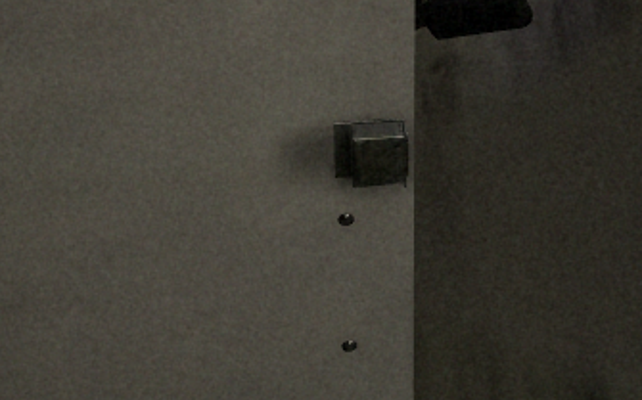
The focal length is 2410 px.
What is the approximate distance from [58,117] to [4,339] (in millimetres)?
169

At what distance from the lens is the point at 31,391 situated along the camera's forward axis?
4.660 ft

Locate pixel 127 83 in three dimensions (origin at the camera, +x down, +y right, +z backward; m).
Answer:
(-0.061, -0.102, -1.271)

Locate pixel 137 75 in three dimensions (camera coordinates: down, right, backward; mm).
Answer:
(-65, -96, -1268)

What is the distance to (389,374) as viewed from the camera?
1444 millimetres

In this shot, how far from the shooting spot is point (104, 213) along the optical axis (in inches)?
52.43

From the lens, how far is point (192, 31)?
1252 millimetres

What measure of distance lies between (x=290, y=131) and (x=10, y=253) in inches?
6.81

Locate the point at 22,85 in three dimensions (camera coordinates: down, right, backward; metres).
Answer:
(-0.060, -0.156, -1.264)

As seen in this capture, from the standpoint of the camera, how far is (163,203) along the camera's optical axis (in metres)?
1.332

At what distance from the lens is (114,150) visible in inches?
51.24

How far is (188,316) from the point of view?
4.570ft

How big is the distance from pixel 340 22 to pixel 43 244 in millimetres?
218

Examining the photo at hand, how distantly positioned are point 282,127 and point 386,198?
81 millimetres

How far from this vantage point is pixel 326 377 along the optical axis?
144.0cm

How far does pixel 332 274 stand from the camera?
1.382 meters
